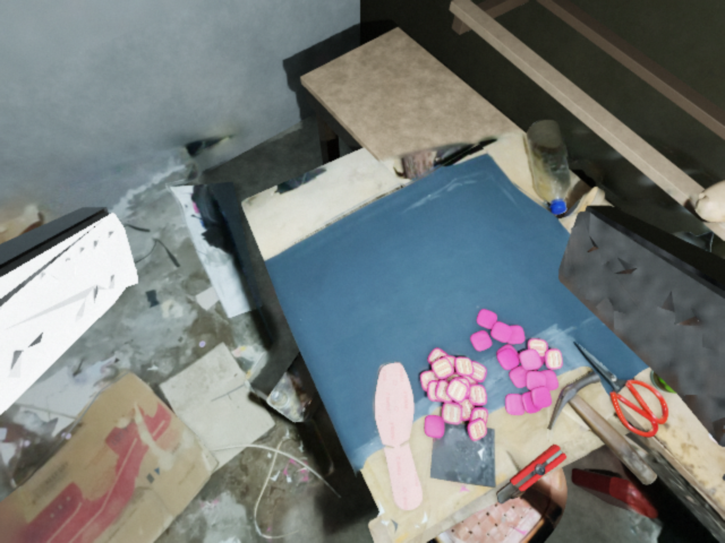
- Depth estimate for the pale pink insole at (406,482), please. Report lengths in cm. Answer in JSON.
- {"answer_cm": 66.8}
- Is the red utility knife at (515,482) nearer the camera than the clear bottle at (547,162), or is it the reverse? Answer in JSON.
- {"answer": "red utility knife"}
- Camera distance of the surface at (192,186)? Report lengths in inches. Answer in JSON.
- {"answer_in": 57.0}
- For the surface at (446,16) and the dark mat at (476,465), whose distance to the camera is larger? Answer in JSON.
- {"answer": "surface at (446,16)"}
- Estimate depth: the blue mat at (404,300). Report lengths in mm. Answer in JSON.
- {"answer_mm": 809}
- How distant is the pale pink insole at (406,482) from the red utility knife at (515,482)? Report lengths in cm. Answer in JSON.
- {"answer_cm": 20.3}
